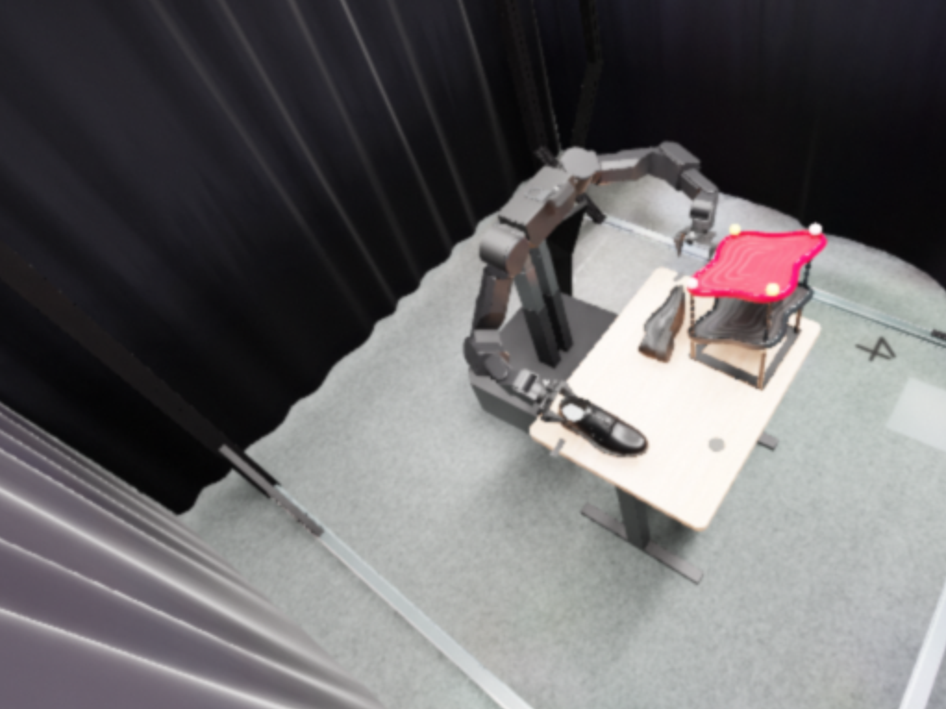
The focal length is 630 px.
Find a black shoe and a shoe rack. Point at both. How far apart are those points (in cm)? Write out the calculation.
Black shoe: at (626, 437), depth ≈ 175.7 cm
Shoe rack: at (745, 313), depth ≈ 188.4 cm
Offset across the image ≈ 51.0 cm
Depth offset = 188.4 - 175.7 = 12.7 cm
Straight-line distance = sqrt(offset across the image^2 + depth offset^2) = sqrt(51.0^2 + 12.7^2) = 52.6 cm
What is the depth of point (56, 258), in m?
2.024
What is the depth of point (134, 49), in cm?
197.7
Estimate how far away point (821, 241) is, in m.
1.637
